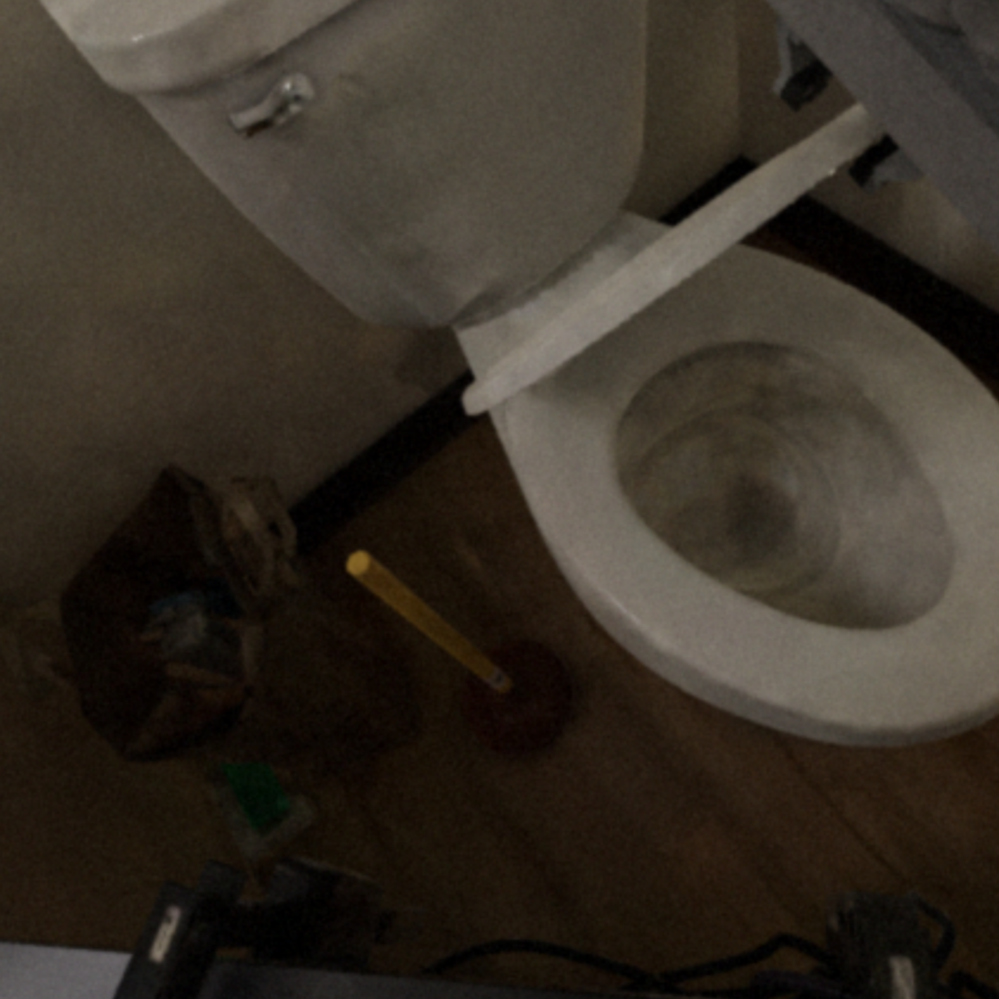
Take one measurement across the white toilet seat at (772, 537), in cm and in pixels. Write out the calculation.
Actual size: about 33.4 cm
Edge pixels: (636, 631), (986, 391)
Size in pixels = sqrt((986 - 636)^2 + (631 - 391)^2) = 424 px
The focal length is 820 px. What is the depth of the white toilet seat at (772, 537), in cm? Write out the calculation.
Distance from the camera = focal length * actual size / size in pixels = 820 * 33.4 / 424 = 64.6 cm
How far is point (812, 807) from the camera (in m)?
0.940
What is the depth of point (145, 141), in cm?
75.4
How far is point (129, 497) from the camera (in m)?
1.023
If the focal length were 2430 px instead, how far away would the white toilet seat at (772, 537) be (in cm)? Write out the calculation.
Distance from the camera = focal length * actual size / size in pixels = 2430 * 33.4 / 424 = 191.4 cm
